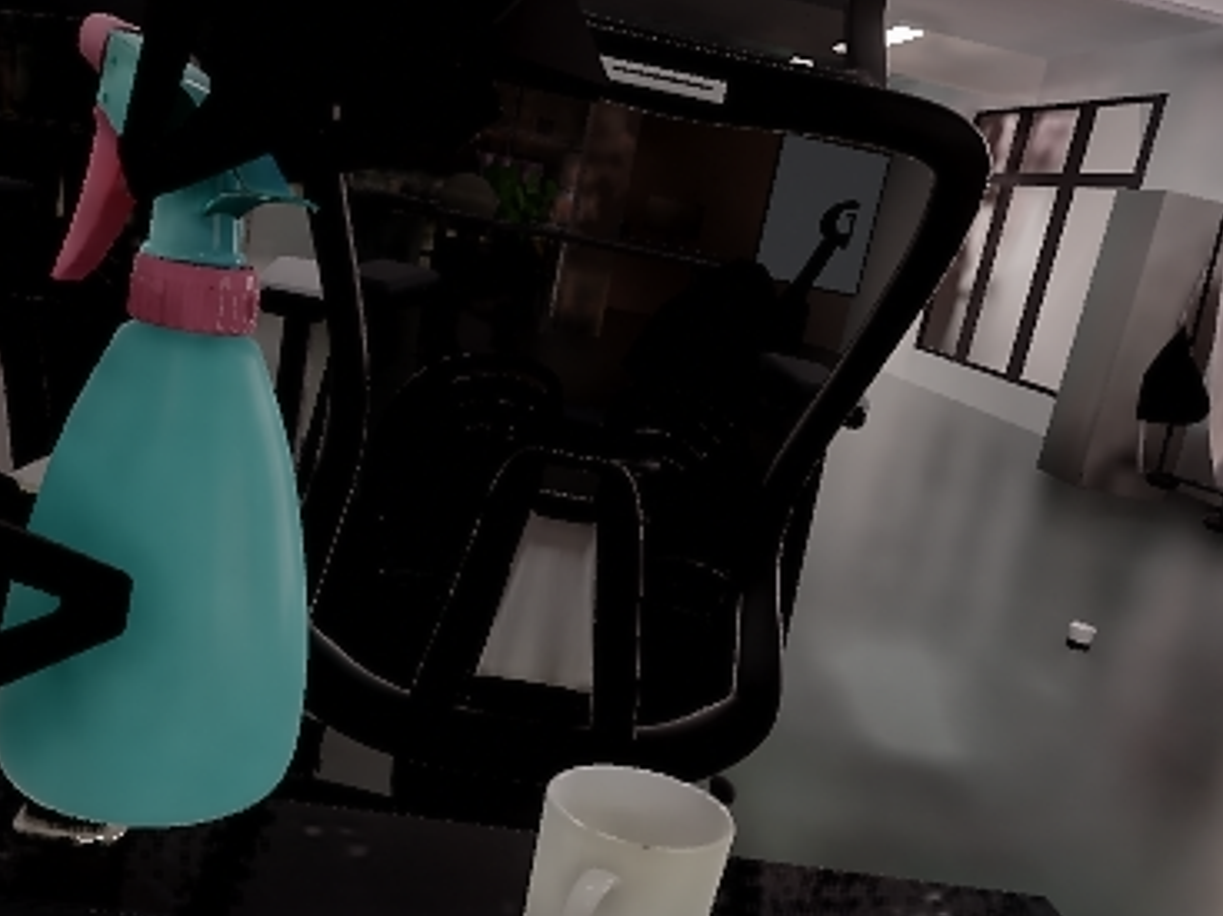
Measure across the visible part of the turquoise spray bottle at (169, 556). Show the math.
Actual span ~ 12.6 cm
Edge pixels: (129, 825), (204, 333)
Apparent span = sqrt((204 - 129)**2 + (825 - 333)**2) = 498 px
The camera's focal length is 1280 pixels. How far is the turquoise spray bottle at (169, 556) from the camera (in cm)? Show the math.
Distance from the camera = focal length * actual span / apparent span = 1280 * 12.6 / 498 = 32.4 cm
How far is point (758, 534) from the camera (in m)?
1.170
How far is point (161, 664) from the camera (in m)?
0.318
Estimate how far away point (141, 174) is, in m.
0.313
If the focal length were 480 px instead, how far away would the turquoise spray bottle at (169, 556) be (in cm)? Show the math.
Distance from the camera = focal length * actual span / apparent span = 480 * 12.6 / 498 = 12.1 cm
